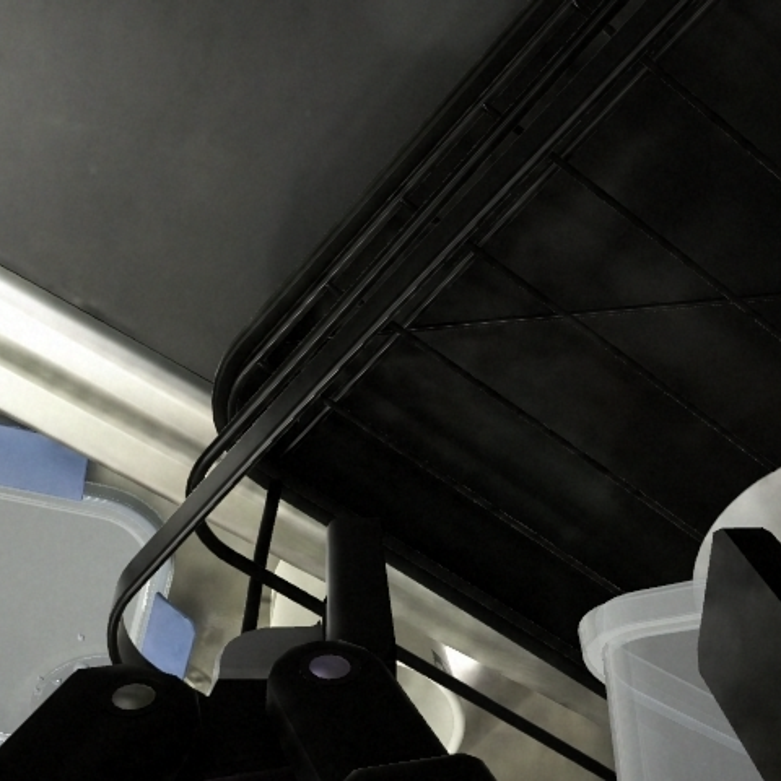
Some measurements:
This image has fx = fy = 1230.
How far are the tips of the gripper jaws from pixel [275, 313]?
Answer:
approximately 5 in
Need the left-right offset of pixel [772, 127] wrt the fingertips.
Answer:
3 in to the right
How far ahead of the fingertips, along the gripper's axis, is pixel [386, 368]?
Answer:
approximately 7 in
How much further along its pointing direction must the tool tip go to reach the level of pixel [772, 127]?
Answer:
approximately 6 in
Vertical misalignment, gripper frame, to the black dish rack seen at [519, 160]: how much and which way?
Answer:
2 in up
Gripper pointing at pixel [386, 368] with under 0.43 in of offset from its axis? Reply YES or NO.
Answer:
NO
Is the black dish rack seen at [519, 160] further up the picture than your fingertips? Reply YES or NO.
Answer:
YES
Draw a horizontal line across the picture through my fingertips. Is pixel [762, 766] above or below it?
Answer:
below
